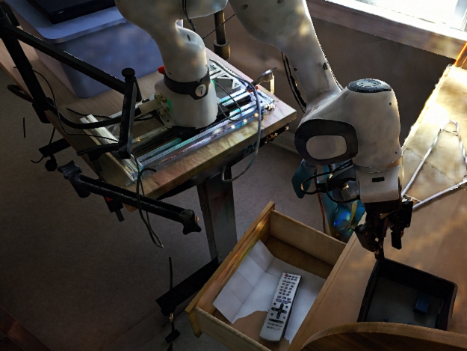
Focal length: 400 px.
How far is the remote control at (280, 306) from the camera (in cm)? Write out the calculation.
True span ≈ 5.2 cm
Edge pixels: (271, 303), (291, 311)
Span in the image = √((291 - 271)² + (311 - 303)²) = 22 px
Depth = focal length × true span / span in the image = 400 × 5.2 / 22 = 94.5 cm
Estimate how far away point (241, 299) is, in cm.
99.2
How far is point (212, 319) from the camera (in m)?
0.858
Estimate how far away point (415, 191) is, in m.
1.043
